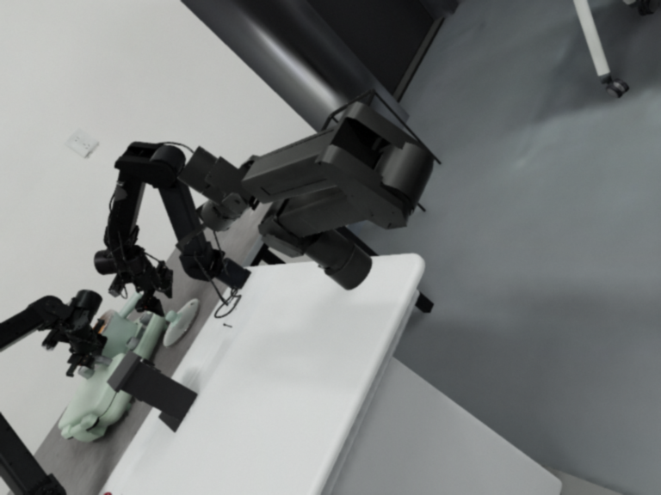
Give me the depth of the clear lid at [171, 339]. Report lengths in cm. Reply in plain English.
=> Roughly 129.9 centimeters from the viewpoint.
Pixel [329, 395]: less than 140 centimeters from camera?
=> Yes.
Checking: how far is pixel [338, 366] from my camera right now (cm)? Reply in plain English.
=> Pixel [338, 366] sits about 67.3 centimeters away.
Let me know the depth of pixel [255, 432]. Report lengths in cm. Reply in plain English.
=> Depth: 73.4 centimeters.
Of pixel [13, 419] and pixel [472, 485], which sits deeper in the scene? Reply in plain English.
=> Pixel [13, 419] is the farther one.
Find the depth of pixel [391, 400]. Report lengths in cm. Reply in plain English.
=> 73.6 centimeters, roughly.
how far apart pixel [472, 485] and pixel [353, 364]
Report lengths in cm. Reply in plain English.
=> It's about 36.5 centimeters.
